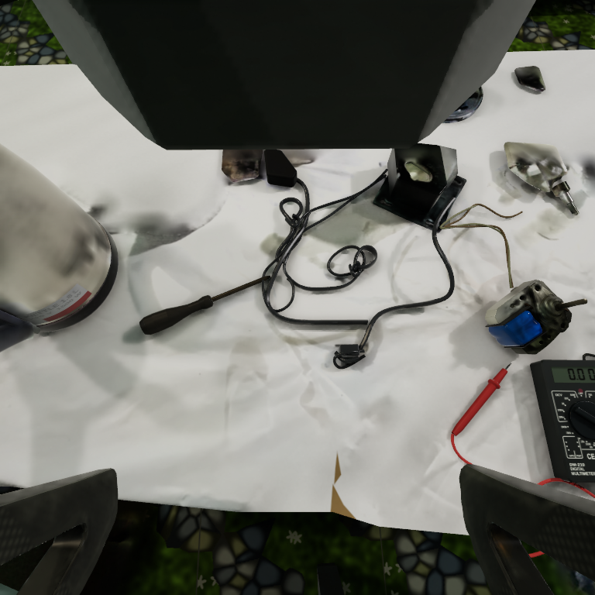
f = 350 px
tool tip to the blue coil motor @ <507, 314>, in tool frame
Shift 236 mm to the right, 6 mm up and 297 mm forward.
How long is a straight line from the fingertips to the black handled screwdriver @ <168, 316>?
Distance is 348 mm.
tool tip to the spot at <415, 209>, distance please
The gap is 450 mm.
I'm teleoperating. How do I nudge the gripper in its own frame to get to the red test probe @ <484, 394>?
The TCP reaches the red test probe @ <484, 394> after a tool-frame translation of 208 mm to the right, 82 mm down and 284 mm forward.
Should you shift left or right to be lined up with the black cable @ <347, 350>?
right
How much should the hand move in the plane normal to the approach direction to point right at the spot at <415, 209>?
Aligning the claw with the spot at <415, 209> in the gripper's own frame takes 163 mm to the right and 135 mm up.
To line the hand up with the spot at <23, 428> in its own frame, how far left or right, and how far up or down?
To center the spot at <23, 428> on the tool axis, the gripper moves 300 mm to the left and 120 mm down.
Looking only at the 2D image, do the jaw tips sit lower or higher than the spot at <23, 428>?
In the 2D image, the jaw tips appear lower than the spot at <23, 428>.
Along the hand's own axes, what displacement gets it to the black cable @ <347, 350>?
The TCP reaches the black cable @ <347, 350> after a tool-frame translation of 59 mm to the right, 37 mm down and 303 mm forward.
